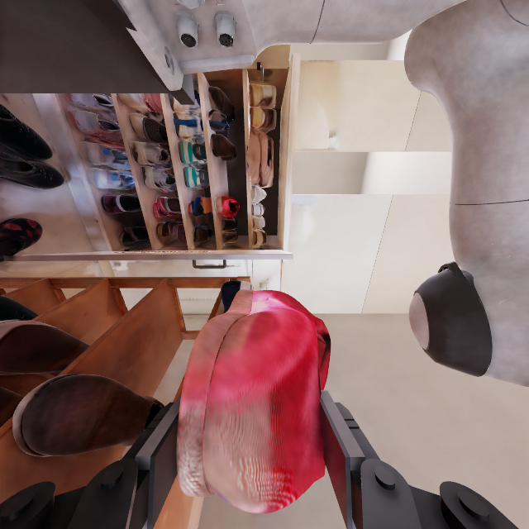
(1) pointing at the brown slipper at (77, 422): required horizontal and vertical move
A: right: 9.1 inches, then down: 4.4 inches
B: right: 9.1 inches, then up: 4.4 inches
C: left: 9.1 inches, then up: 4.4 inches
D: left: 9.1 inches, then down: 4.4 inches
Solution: D
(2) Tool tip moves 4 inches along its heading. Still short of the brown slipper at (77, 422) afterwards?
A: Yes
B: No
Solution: A
